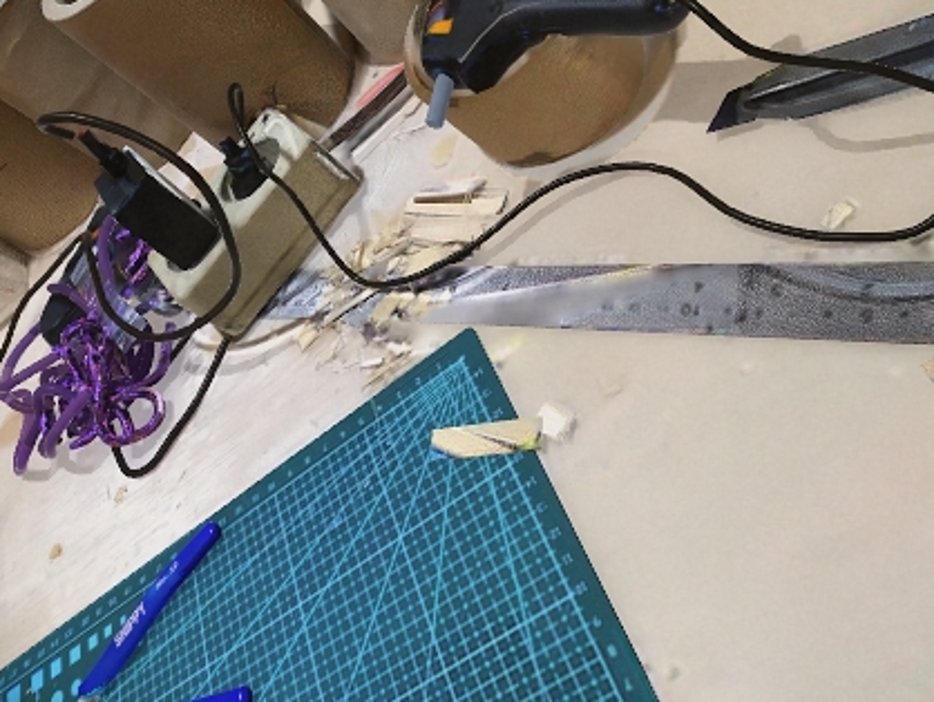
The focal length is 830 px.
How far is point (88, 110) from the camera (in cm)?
50.0
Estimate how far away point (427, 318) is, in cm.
34.9
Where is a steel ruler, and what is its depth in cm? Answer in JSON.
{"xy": [532, 298], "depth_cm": 32.2}
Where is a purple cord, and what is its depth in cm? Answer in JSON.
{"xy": [117, 363], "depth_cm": 41.8}
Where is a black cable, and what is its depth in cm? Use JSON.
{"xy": [226, 300], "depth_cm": 37.0}
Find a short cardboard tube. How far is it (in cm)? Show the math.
Pixel: (573, 106)
Endpoints: (476, 144), (643, 49)
Size in the image = √((643 − 476)² + (144 − 49)²) = 192 px
Physical size ≈ 7.8 cm
Distance = focal length × physical size ÷ size in the image = 830 × 7.8 ÷ 192 = 33.7 cm
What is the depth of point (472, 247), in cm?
34.3
